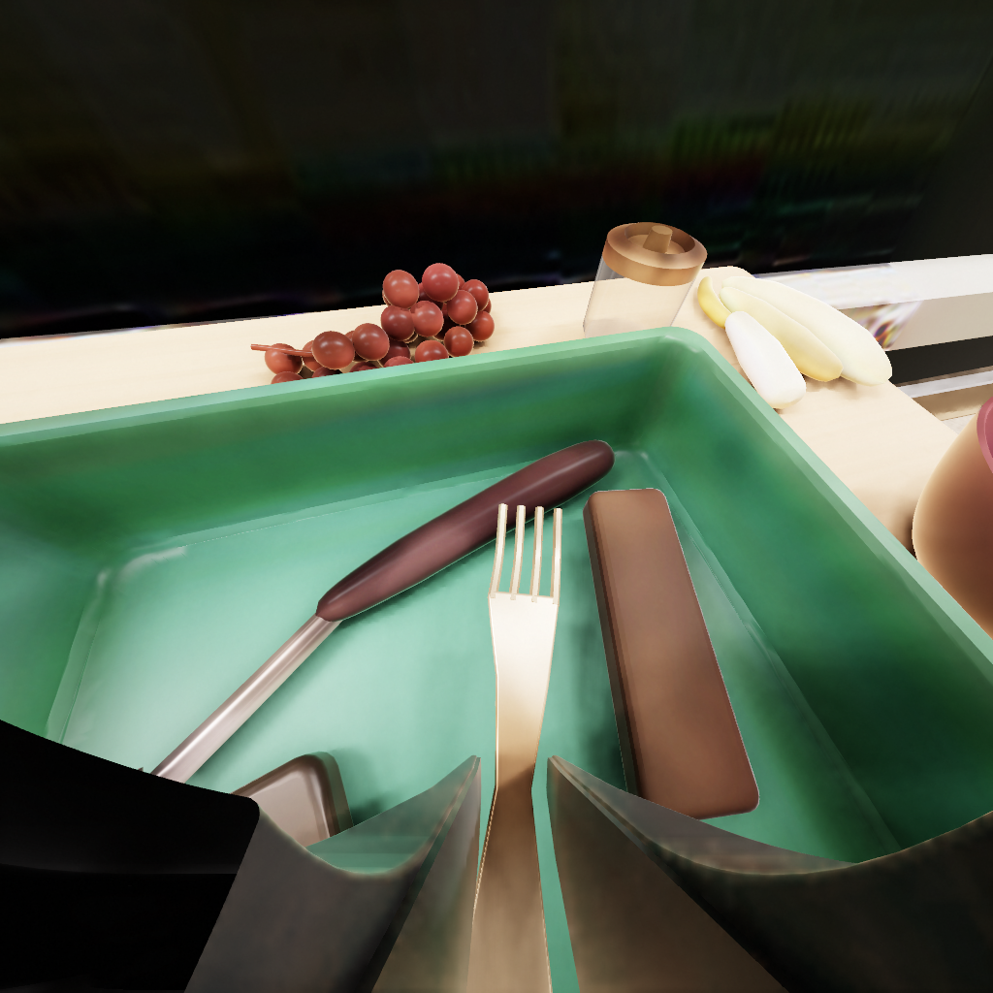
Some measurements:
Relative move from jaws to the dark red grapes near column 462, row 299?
27 mm to the left; 171 mm up; 181 mm forward
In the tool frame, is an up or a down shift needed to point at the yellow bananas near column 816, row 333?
up
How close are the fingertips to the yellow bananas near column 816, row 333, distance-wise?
359 mm
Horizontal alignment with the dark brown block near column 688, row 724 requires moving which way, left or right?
right
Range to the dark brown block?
115 mm
